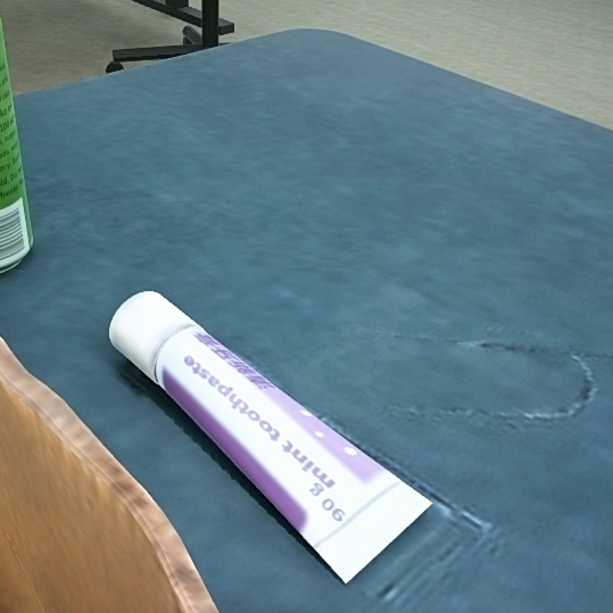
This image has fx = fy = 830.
(1) Using depth, how far is point column 296, row 525 from point column 22, row 491 (inches)? Just the number.
Solution: 6.1
(2) Give me the depth of point column 308, row 604. (in inches) Just the number.
Solution: 11.8
(3) Give me the range from the camera to point column 22, row 491. (in inches) Just the number.
Solution: 7.3
(4) How far does the camera sit from point column 19, row 299 (inches)? Just the number.
Solution: 17.3
(5) When you look at this photo, can you tell me which of the two, point column 52, row 143 or point column 213, row 371, is positioned farther away from the camera that took it?
Solution: point column 52, row 143
